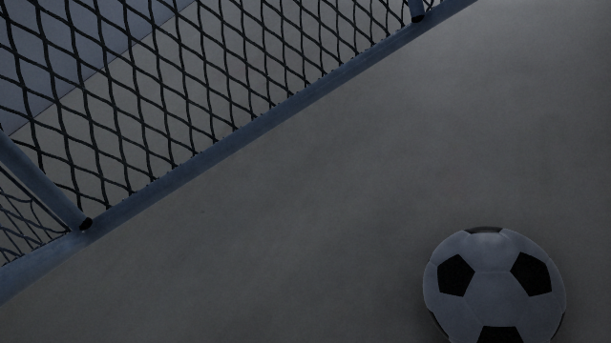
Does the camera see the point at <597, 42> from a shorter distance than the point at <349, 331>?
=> No.
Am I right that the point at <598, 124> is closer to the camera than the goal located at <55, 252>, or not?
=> No.
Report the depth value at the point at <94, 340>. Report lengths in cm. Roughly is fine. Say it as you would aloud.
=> Sixteen centimetres.
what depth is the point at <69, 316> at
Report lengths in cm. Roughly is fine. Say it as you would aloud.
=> Eighteen centimetres.
